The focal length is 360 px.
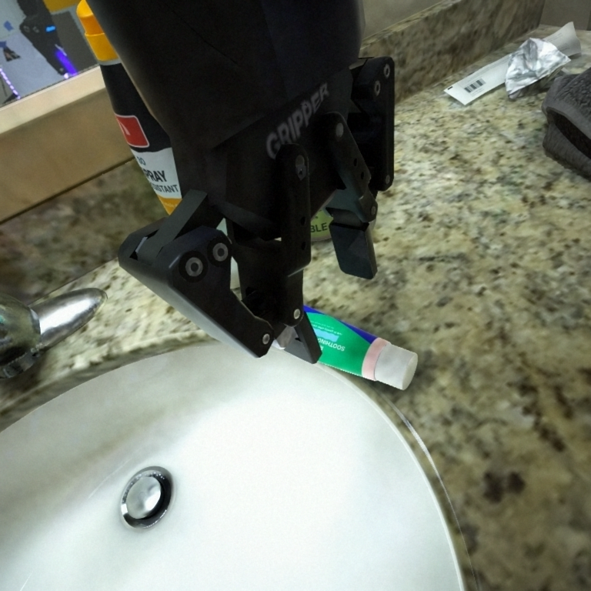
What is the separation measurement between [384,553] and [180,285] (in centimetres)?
24.9

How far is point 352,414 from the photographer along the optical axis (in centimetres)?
28.3

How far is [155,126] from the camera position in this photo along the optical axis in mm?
201

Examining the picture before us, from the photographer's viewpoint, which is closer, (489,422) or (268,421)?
(489,422)

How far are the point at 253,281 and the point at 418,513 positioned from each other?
19.2 cm

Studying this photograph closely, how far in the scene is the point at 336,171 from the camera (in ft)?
0.493

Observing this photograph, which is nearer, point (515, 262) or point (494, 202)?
point (515, 262)

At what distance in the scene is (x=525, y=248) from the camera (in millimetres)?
270

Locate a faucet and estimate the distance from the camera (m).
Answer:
(43,321), 0.305 m

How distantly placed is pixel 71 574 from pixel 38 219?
31.8cm

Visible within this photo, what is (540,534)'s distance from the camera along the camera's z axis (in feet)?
0.553

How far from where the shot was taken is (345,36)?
0.091m

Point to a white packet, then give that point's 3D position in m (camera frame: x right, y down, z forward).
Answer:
(492,77), at (0.226, -0.251, 0.418)

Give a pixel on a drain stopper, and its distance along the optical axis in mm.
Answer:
[138, 503], 351 mm

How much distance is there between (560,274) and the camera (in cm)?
25.1

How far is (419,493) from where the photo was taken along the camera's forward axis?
0.759ft

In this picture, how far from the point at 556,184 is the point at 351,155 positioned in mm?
259

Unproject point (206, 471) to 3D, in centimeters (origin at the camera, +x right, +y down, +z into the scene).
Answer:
(-8.9, 17.6, 36.4)

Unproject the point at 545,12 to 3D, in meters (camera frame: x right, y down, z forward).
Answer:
(0.353, -0.399, 0.513)

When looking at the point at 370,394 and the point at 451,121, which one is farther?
the point at 451,121
